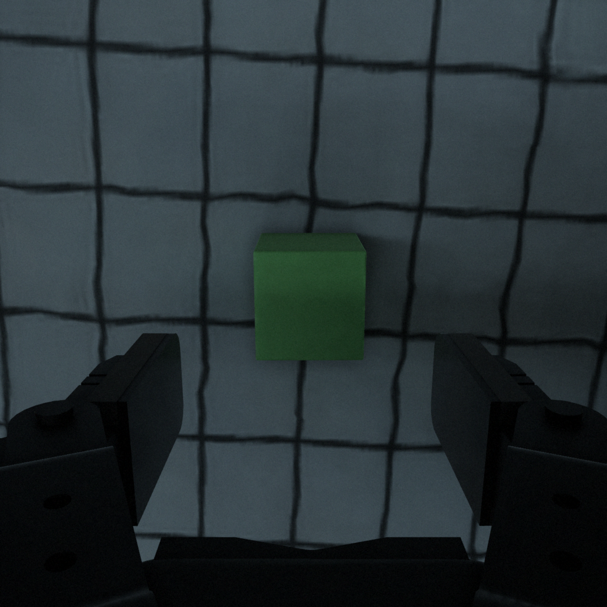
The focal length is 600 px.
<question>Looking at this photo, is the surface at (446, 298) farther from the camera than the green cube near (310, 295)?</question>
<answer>Yes</answer>
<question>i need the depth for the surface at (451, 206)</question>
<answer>8.5 in, roughly.</answer>
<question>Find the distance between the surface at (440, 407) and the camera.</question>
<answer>Its depth is about 4.9 in.</answer>
